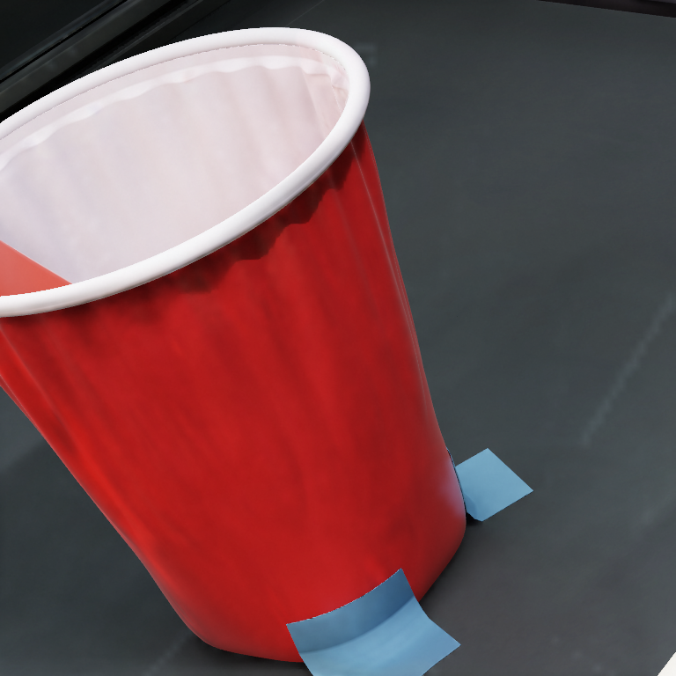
Camera distance of the red cup at (272, 384)?
Maybe 443 mm.
The blue tape at (327, 639) is how far from the camera?
Close to 481 mm.
how far apart the red cup at (272, 384) and the blue tape at (327, 639)
Straight line: 67 mm.
Guess how far point (363, 102) is from the lens.
It's 443 mm away.
Judge whether point (209, 551) lies more than 200 mm away from the camera.
yes
